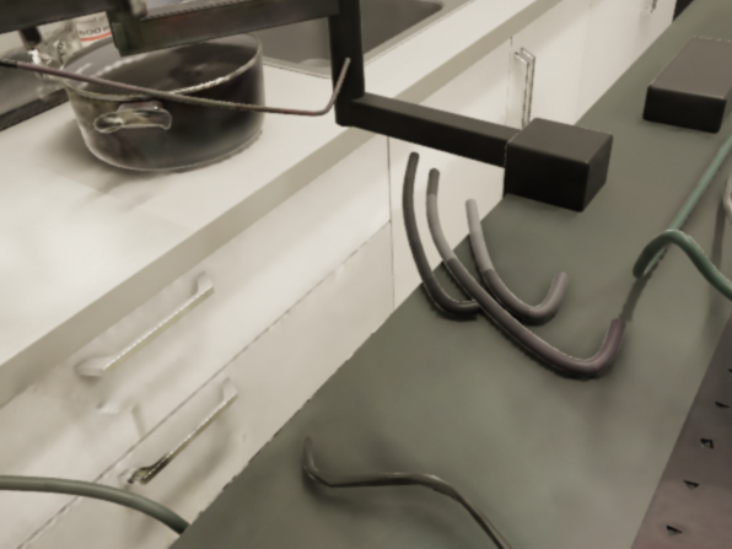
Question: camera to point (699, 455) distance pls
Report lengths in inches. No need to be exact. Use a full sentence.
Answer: The scene depth at point (699, 455) is 12 inches.

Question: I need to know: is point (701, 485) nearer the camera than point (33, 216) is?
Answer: yep

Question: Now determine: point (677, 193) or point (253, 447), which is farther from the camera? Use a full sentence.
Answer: Comparing point (253, 447) and point (677, 193), the more distant object is point (253, 447).

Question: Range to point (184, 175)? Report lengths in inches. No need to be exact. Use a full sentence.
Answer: Looking through the camera, point (184, 175) is about 33 inches away.

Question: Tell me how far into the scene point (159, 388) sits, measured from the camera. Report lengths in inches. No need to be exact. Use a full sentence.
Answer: Relative to the camera, point (159, 388) sits at a depth of 32 inches.

